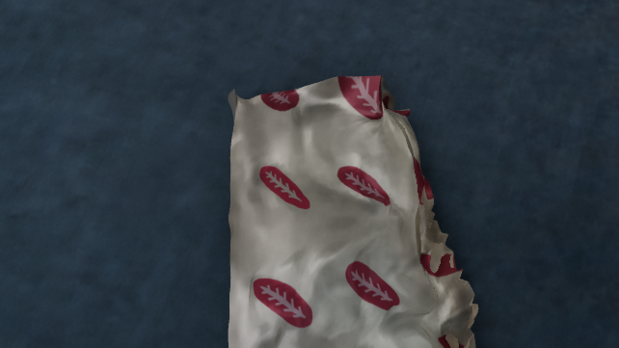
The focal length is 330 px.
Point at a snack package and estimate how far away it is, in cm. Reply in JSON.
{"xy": [325, 281], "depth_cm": 11.1}
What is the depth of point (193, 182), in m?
0.148
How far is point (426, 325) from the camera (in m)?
0.114
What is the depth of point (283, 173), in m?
0.120
